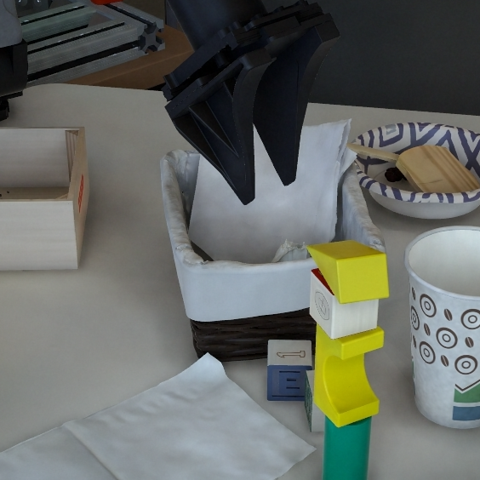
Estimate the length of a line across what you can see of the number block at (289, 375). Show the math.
Physical size ≈ 4.2 cm
Opposite edges: (289, 339), (289, 400)
Size in the image = 400 − 339 = 61 px
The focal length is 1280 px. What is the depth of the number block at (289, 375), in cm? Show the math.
Depth = focal length × physical size ÷ size in the image = 1280 × 4.2 ÷ 61 = 88.1 cm
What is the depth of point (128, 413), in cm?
85.6
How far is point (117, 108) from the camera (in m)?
1.278
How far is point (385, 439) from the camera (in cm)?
84.3
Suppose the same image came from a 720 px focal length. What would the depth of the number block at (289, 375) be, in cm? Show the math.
Depth = focal length × physical size ÷ size in the image = 720 × 4.2 ÷ 61 = 49.6 cm
